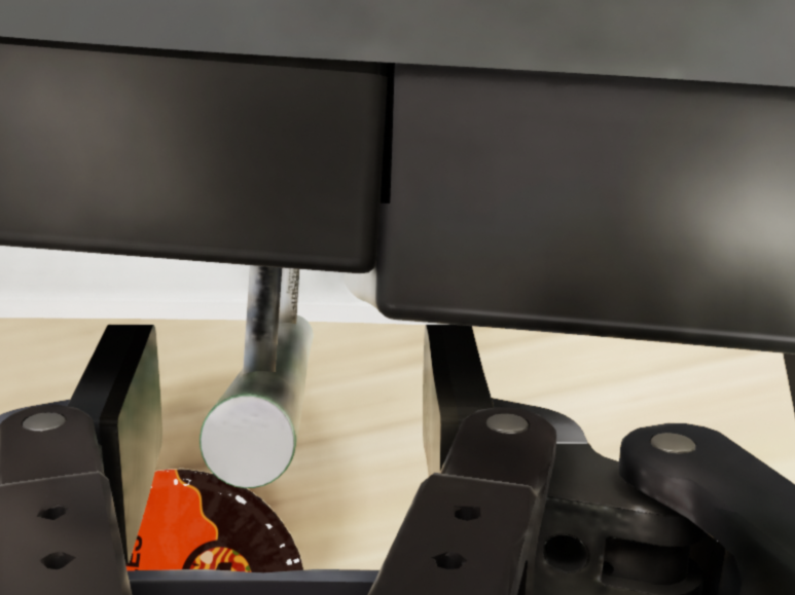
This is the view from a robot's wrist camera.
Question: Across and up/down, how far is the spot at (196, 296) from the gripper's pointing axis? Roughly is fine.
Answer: left 2 inches, down 2 inches

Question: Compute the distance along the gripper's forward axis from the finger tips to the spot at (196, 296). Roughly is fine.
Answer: 8 inches

